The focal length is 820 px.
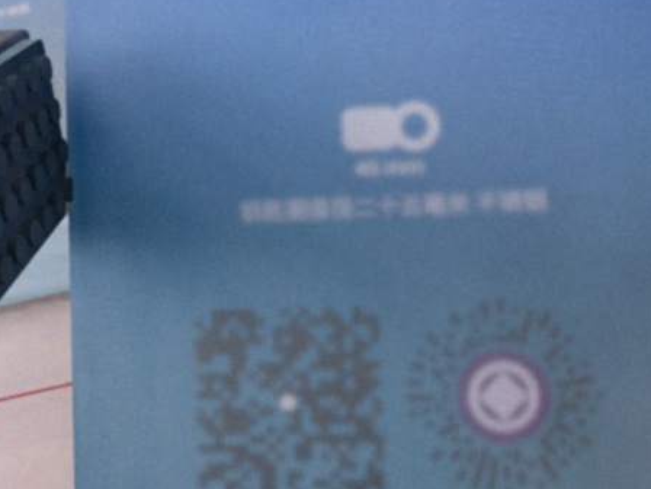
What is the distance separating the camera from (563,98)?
3.85 inches

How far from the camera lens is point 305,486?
10.2cm

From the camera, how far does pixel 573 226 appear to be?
9.8 cm

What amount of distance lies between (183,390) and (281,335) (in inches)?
0.56

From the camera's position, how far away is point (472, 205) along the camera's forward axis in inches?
3.91

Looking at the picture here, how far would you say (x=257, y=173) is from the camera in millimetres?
102

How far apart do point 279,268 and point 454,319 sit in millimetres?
22

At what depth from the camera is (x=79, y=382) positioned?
10.5cm

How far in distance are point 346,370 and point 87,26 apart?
5.4cm

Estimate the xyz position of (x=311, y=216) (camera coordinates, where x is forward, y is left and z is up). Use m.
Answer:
(0.102, 0.002, 0.004)

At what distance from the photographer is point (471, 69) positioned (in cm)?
9.9

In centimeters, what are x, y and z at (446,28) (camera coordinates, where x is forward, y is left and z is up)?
(10.0, -1.5, 2.6)

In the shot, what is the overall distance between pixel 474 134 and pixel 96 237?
4.9 cm

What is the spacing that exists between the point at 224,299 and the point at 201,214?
0.036 feet

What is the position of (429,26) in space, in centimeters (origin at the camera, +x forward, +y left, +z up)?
(10.0, -1.3, 2.7)

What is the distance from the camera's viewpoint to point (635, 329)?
0.097m

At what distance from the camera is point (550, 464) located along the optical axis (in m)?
0.098

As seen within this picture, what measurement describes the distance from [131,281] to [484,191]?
0.045m
